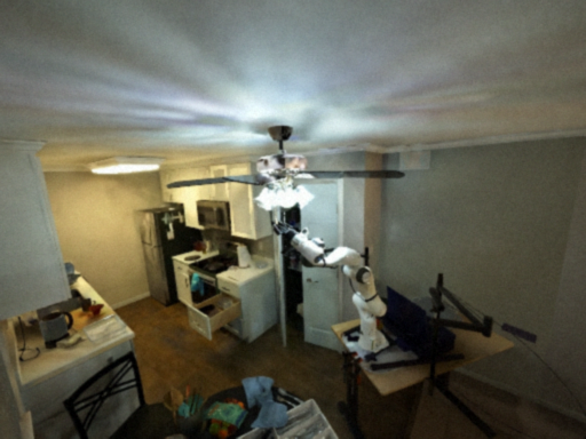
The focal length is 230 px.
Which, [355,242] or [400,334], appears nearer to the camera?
[400,334]

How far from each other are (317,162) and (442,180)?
1.26m

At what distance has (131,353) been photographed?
179.4 cm

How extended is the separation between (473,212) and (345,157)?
131.6 cm

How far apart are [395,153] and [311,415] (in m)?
2.43

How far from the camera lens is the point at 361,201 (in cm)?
233.9

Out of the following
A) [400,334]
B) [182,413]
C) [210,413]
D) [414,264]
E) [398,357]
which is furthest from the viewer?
[414,264]

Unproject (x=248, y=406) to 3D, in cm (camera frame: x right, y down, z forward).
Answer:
(-27.6, 117.1, 145.0)

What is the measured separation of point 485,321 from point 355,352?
0.95 metres

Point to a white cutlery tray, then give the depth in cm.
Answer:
(330, 432), 126.7 cm

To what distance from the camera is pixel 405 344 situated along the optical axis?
5.696ft

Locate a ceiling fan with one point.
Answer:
(218, 178)

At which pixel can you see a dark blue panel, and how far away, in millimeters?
(403,306), 1797 millimeters

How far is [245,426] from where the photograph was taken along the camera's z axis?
1.33m

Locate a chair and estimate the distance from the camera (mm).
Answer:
(143,416), 1683 mm

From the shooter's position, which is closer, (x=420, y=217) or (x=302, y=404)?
(x=302, y=404)

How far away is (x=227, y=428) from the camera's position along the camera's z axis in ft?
4.27

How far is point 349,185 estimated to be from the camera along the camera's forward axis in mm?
2386

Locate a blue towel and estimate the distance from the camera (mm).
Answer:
(253, 386), 1581 mm

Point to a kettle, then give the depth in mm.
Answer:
[53,325], 1795 mm

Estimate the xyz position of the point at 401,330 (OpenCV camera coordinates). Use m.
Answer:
(0.849, 0.876, 1.820)

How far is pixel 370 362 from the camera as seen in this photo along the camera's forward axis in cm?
162.6

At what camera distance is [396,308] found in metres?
1.89
